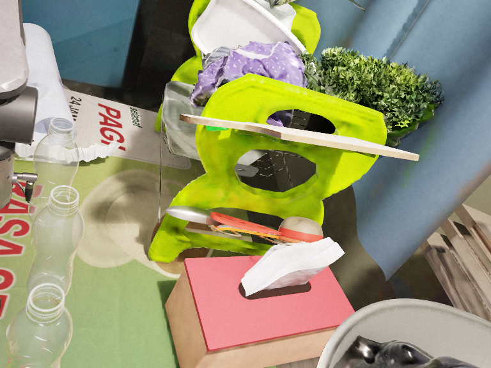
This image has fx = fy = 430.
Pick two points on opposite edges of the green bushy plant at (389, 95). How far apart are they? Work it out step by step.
True size ≈ 21.1 cm
Opposite edges: (324, 49), (425, 121)
Size in pixels = √((425 - 324)² + (121 - 49)²) = 124 px
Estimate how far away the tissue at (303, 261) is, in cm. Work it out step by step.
True size ≈ 15.1 cm
Opposite edges: (244, 273), (344, 253)
Size in pixels = √((344 - 244)² + (273 - 253)²) = 102 px
Depth = focal length · true size / size in pixels = 430 · 15.1 / 102 = 63.7 cm
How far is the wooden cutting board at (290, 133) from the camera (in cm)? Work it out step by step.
True size ≈ 29.2 cm
Opposite edges: (179, 116), (419, 154)
Size in pixels = √((419 - 179)² + (154 - 116)²) = 243 px
Depth = focal length · true size / size in pixels = 430 · 29.2 / 243 = 51.7 cm
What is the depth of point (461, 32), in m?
0.653
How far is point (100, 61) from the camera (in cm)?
233.5
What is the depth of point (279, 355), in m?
0.693
